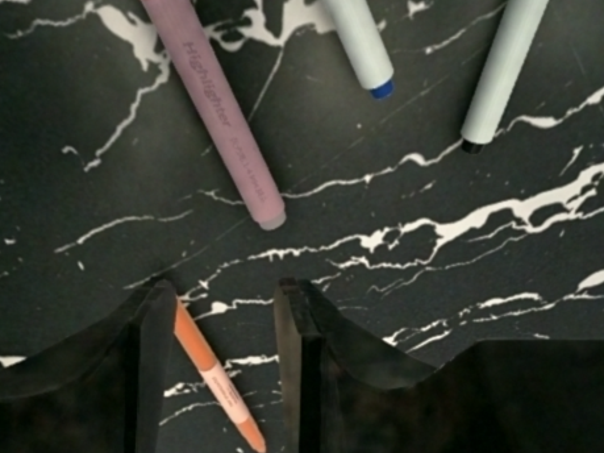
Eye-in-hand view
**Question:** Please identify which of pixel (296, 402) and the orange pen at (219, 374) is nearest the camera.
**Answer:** I'd say pixel (296, 402).

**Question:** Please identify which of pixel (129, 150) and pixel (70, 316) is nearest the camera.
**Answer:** I'd say pixel (129, 150).

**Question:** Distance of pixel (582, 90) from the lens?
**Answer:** 7.1 inches.

